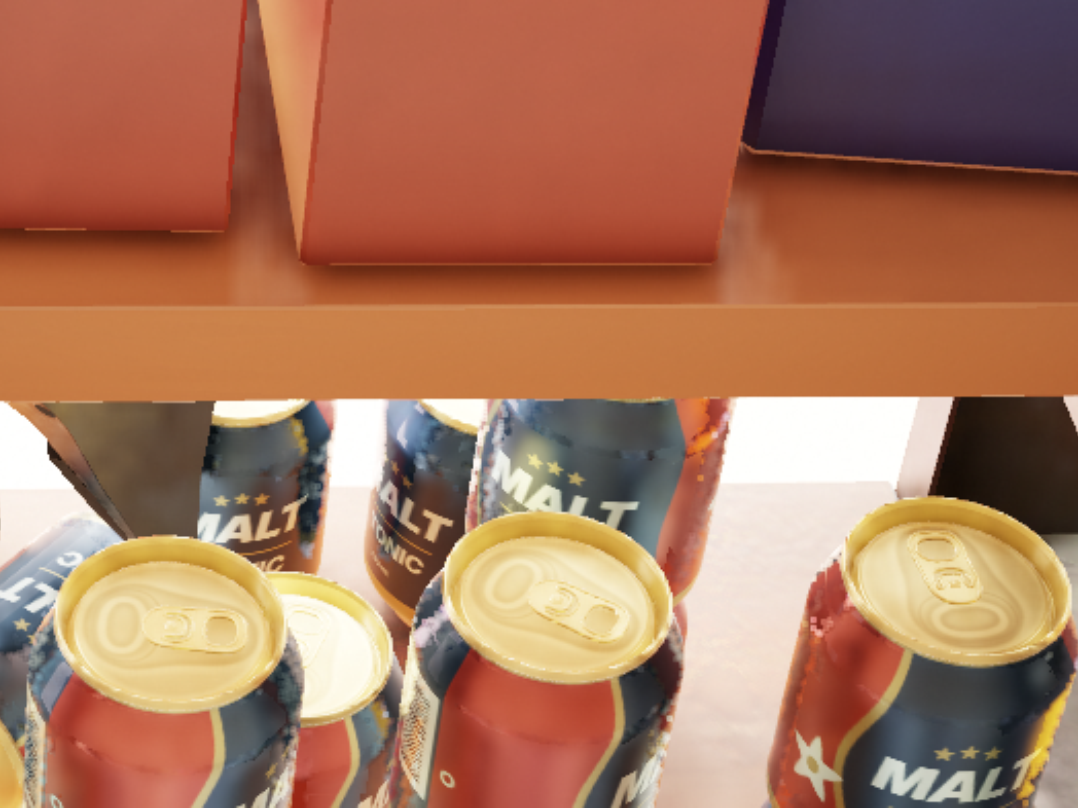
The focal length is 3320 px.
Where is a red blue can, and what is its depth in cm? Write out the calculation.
Location: (918, 593)
Edges: (798, 636), (1067, 702)
Apparent span = √((1067 - 798)² + (702 - 636)²) = 277 px
True span ≈ 6.4 cm
Depth = focal length · true span / apparent span = 3320 · 6.4 / 277 = 76.7 cm
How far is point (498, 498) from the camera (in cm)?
87.4
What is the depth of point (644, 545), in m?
0.863
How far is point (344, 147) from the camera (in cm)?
59.4
